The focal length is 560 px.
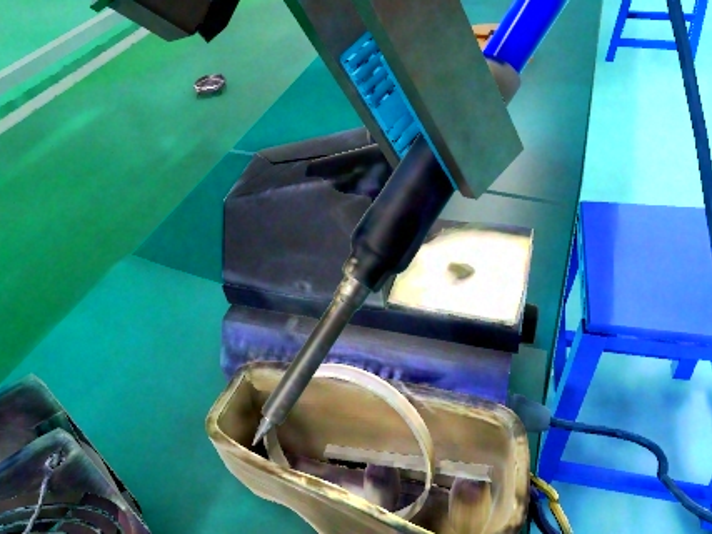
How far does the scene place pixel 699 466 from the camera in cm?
103.3

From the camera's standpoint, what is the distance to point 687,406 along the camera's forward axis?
3.686 ft

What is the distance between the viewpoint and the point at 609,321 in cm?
74.1

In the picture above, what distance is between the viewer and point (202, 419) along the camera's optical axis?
35.5 cm

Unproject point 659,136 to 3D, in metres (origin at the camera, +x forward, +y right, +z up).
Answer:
(1.840, 0.985, 0.425)

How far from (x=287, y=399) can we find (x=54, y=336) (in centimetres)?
33.5

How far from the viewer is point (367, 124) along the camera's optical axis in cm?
17.5

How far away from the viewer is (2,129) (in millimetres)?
703

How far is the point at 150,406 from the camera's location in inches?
14.43

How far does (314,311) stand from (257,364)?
3.7 cm

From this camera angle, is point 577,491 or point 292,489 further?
point 577,491

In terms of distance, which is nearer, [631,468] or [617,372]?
[631,468]

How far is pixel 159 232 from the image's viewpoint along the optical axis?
51.3 centimetres

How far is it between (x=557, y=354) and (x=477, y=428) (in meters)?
0.782

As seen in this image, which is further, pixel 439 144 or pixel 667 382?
pixel 667 382

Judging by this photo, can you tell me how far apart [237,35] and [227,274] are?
27.66 inches

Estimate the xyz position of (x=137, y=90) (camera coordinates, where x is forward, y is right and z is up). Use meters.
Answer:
(0.753, -0.295, 0.237)
